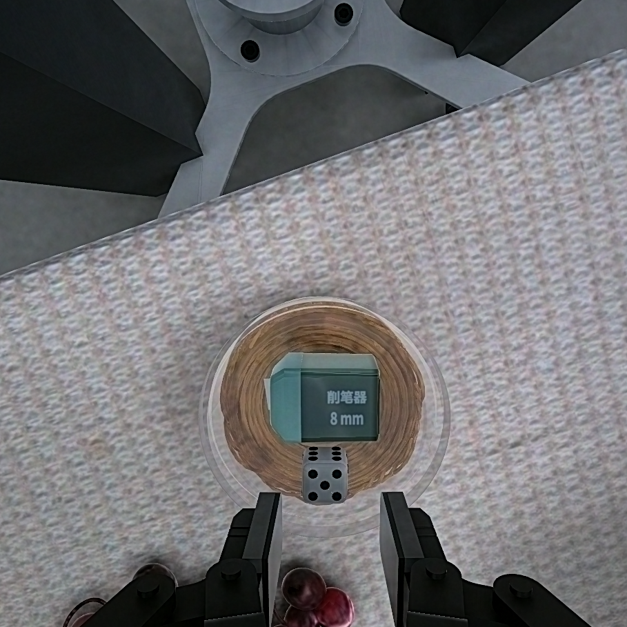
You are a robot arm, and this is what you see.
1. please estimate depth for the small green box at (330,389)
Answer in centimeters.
approx. 16.5 cm
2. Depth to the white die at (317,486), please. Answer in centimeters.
approx. 17.9 cm
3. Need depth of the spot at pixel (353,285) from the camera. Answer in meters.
approx. 0.249 m
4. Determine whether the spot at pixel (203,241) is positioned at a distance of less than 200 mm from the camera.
no
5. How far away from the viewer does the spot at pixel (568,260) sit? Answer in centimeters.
approx. 24.6 cm
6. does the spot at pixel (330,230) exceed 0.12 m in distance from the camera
yes
